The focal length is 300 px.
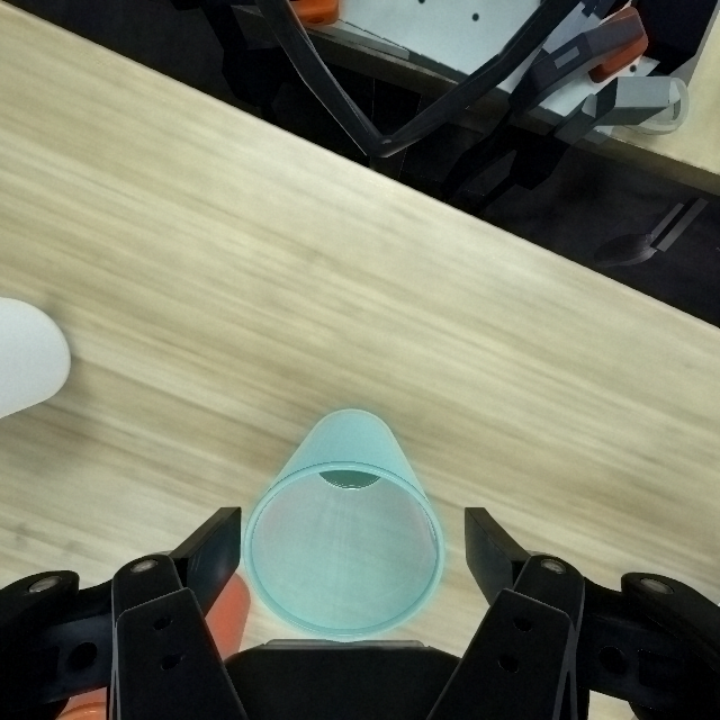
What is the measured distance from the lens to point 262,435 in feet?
0.637

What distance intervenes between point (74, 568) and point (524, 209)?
125.3 cm

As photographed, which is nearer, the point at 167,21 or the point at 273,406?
the point at 273,406

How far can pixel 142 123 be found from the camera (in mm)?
162

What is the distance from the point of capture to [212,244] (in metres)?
0.173

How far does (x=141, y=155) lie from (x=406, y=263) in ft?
0.511

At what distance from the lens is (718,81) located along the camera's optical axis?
237 mm

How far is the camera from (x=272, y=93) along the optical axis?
11.90 inches

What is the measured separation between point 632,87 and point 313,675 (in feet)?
1.048

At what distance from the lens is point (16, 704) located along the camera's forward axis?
6.1cm

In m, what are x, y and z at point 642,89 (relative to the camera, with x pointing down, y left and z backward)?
(-0.171, -0.179, -0.192)

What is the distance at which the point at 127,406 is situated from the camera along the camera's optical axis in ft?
0.627

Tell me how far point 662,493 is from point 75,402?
38.1 centimetres

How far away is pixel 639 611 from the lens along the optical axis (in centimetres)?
6.8

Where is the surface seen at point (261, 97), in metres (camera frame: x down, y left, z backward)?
(-0.247, 0.093, -0.287)

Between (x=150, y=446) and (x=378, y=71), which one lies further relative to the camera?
(x=378, y=71)

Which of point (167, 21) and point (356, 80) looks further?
point (167, 21)
